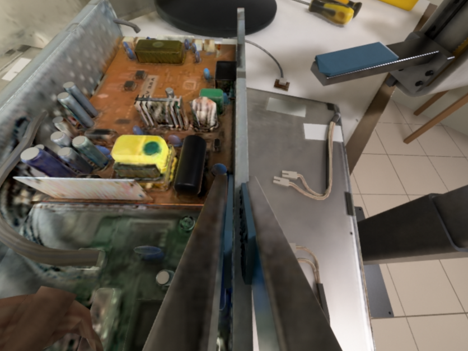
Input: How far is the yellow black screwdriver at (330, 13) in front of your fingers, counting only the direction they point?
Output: Around 12.3 inches forward.
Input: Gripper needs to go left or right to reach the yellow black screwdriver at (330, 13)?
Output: Going by the photo, right.
